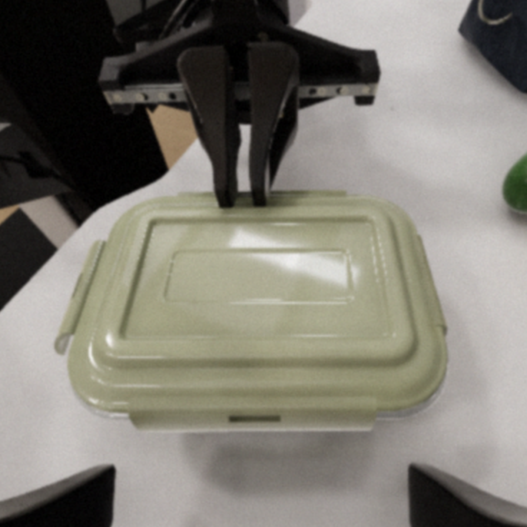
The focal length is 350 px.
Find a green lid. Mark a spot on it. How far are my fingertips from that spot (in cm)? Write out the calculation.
Where the fingertips would meet: pixel (264, 493), depth ≈ 12.4 cm
Green lid: pixel (344, 315), depth ≈ 13.1 cm
Forward = object depth - fingertip depth = 13.1 - 12.4 = 0.7 cm
Right of the fingertips ≈ 2.9 cm
Down from the fingertips ≈ -6.2 cm
Straight-line distance = √(forward² + right² + down²) = √(0.7² + 2.9² + (-6.2)²) = 6.9 cm
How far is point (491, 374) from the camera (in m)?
0.178
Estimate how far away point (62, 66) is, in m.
0.394
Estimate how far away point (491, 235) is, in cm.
22.7
